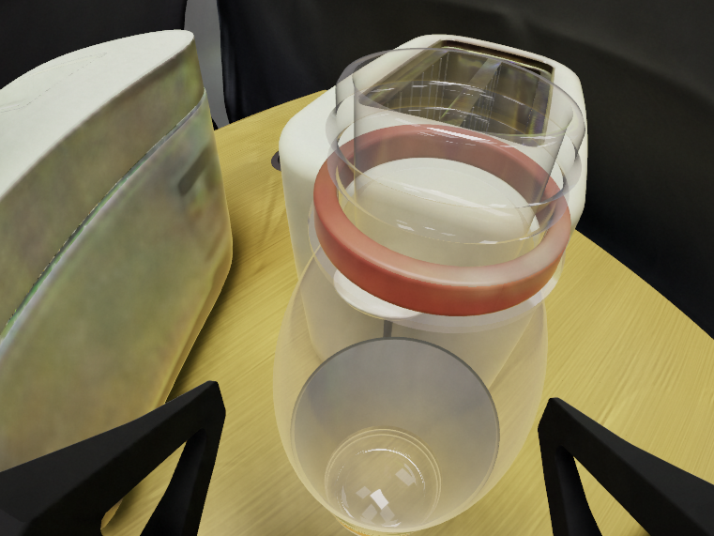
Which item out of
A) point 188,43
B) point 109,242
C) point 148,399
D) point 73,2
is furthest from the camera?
point 73,2

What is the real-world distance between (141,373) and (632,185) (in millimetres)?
466

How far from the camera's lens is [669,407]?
21.6cm

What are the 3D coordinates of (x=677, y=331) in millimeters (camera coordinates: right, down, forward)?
(293, 54, 262)

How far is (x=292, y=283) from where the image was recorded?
0.998 feet

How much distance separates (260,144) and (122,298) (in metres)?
0.339

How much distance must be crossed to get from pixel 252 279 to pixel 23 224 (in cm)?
21.3

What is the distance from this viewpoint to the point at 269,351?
0.263 meters

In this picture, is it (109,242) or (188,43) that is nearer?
(109,242)

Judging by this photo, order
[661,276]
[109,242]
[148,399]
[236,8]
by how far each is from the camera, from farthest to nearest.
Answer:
[236,8], [661,276], [148,399], [109,242]

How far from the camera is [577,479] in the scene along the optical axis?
83mm

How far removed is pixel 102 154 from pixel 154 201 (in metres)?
0.043

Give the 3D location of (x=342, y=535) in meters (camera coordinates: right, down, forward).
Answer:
(-0.011, 0.150, 0.180)

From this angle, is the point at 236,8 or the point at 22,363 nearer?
the point at 22,363

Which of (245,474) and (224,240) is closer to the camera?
(245,474)

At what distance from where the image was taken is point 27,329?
10.5cm

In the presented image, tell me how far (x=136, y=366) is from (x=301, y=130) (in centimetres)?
14.6

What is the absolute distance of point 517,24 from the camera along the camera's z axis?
332mm

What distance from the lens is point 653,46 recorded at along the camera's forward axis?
0.804 ft

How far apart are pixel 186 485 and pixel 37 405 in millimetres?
84

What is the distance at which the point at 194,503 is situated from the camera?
0.280 feet

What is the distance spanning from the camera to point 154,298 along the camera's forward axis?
18.7cm

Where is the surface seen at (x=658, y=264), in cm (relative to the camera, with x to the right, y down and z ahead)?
(34.4, -1.0, 34.7)
